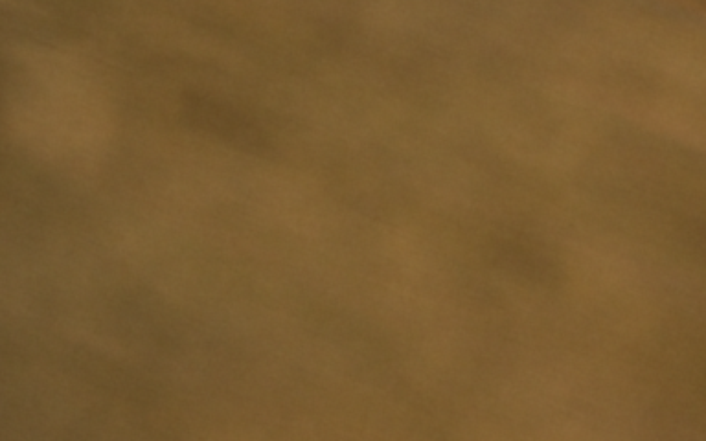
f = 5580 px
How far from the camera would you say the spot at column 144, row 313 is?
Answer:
around 1.22 metres
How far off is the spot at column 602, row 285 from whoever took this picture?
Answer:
around 1.23 metres
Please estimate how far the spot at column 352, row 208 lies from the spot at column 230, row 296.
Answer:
around 0.04 metres
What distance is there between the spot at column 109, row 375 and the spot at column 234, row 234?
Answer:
around 0.05 metres
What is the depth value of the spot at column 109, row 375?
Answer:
around 1.21 metres
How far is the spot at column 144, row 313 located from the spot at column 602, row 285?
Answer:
around 0.10 metres
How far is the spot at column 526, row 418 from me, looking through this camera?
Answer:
around 1.21 metres
